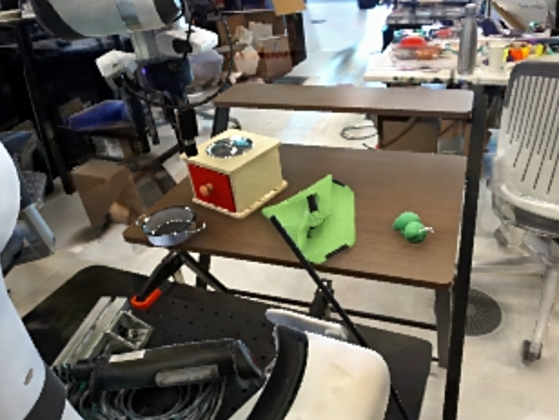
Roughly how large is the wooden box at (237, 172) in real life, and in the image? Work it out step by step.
Actual size ≈ 18.7 cm
Edge pixels: (192, 187), (279, 160)
Apparent size = √((279 − 192)² + (187 − 160)²) = 91 px
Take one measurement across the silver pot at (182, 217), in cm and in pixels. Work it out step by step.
Actual size ≈ 10.3 cm
Edge pixels: (146, 234), (195, 218)
Apparent size = √((195 − 146)² + (234 − 218)²) = 52 px
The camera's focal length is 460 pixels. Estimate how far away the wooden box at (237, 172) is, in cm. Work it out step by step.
Depth = focal length × actual size ÷ apparent size = 460 × 18.7 ÷ 91 = 94.5 cm
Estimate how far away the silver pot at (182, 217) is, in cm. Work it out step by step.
Depth = focal length × actual size ÷ apparent size = 460 × 10.3 ÷ 52 = 91.1 cm
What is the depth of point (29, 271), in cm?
195.7
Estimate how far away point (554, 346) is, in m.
1.444
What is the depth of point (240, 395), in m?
0.548
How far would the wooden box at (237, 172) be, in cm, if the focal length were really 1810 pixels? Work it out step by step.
Depth = focal length × actual size ÷ apparent size = 1810 × 18.7 ÷ 91 = 371.9 cm
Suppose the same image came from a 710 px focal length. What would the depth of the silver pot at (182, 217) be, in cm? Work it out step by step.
Depth = focal length × actual size ÷ apparent size = 710 × 10.3 ÷ 52 = 140.6 cm
